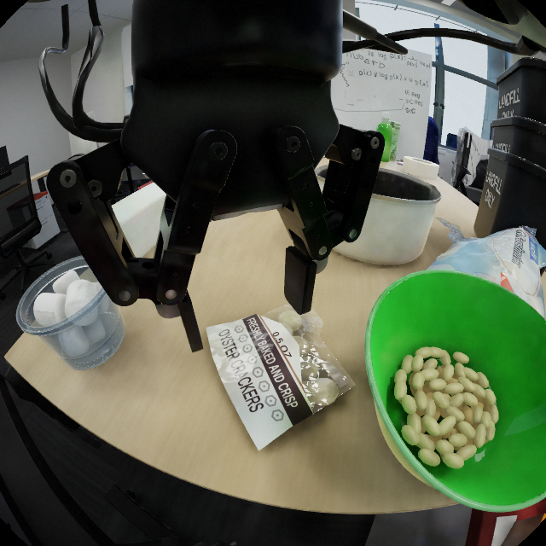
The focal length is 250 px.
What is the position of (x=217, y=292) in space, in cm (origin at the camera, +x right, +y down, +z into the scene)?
(-5.3, 1.9, 24.1)

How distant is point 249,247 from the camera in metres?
0.310

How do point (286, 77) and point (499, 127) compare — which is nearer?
point (286, 77)

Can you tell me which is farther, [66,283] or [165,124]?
[66,283]

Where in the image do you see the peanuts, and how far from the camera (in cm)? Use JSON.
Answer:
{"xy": [473, 418], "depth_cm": 10.7}

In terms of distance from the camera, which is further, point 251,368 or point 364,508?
point 251,368

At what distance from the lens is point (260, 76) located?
6.4 cm

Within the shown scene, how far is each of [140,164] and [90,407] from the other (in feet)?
0.566

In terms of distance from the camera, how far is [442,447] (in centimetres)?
9.5

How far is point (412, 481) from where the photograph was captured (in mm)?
96

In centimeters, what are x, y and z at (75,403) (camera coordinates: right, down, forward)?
(-14.8, 9.8, 13.1)

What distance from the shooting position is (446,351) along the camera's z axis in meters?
0.160

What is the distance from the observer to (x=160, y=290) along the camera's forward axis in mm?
91

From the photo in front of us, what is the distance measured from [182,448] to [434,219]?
0.507 meters

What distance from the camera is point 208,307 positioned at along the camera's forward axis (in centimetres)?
22.3

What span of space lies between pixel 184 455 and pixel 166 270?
0.373ft

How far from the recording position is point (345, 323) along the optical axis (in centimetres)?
20.6

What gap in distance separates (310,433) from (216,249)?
0.775 feet
